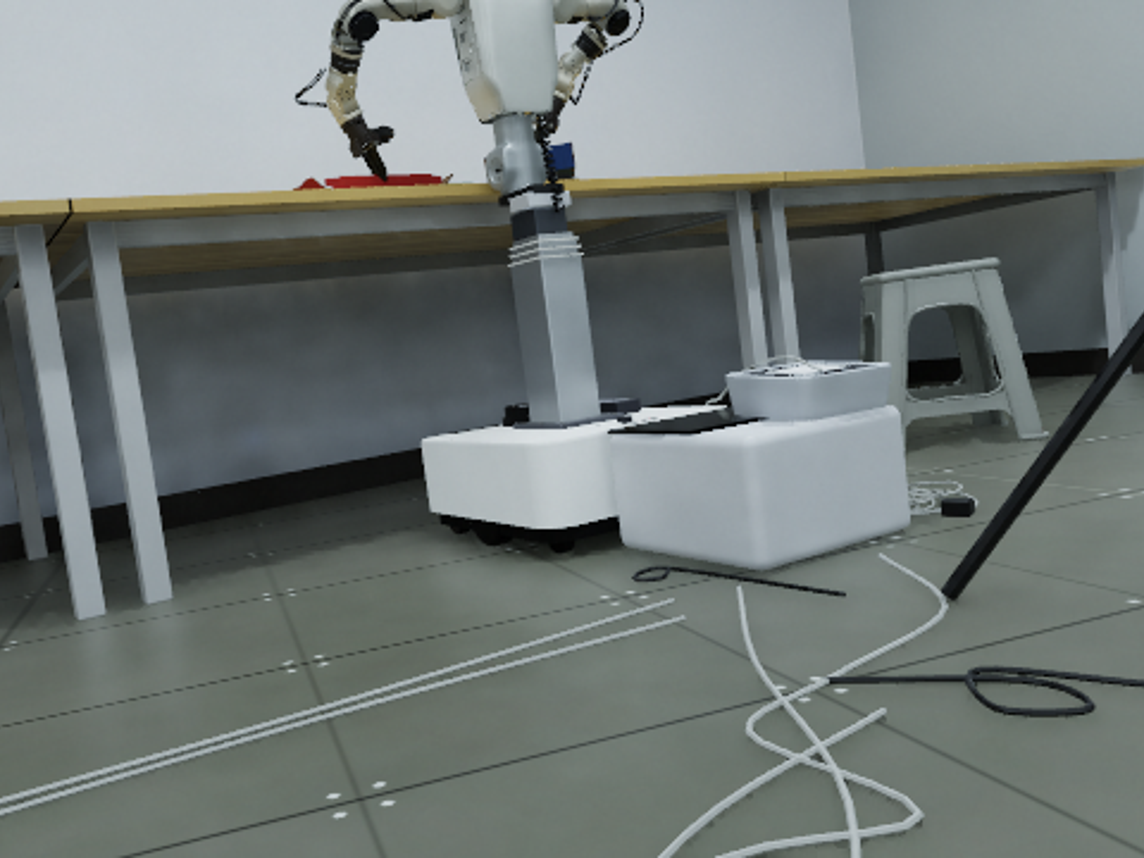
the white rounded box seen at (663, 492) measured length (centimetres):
49
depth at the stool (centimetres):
258
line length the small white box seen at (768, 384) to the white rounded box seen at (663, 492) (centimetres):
25
